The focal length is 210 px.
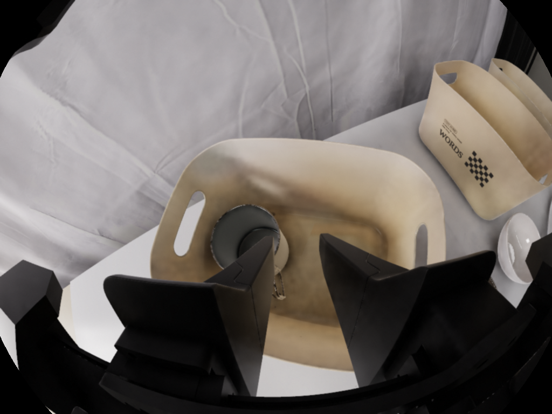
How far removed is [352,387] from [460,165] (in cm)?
36.2

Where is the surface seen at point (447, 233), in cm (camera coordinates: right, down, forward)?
(26.4, 4.0, 24.6)

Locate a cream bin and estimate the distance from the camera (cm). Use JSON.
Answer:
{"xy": [503, 154], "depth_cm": 14.1}

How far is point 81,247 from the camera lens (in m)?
0.408

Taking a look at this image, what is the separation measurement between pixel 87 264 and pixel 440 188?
36.69 inches

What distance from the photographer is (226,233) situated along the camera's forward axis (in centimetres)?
26.9

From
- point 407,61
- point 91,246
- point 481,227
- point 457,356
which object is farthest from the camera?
point 91,246

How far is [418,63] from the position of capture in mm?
350

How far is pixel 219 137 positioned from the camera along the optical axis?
359 mm

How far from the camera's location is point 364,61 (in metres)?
0.312

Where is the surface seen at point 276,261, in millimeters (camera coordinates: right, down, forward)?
(1, 62, 236)

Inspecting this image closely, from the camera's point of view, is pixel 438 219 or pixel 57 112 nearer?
pixel 438 219

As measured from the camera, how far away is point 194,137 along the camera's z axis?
0.336m

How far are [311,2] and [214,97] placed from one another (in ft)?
0.697

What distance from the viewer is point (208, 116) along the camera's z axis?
311mm

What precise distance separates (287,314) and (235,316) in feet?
0.798

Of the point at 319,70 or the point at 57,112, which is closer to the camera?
the point at 57,112

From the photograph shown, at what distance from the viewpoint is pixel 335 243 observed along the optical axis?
85 millimetres
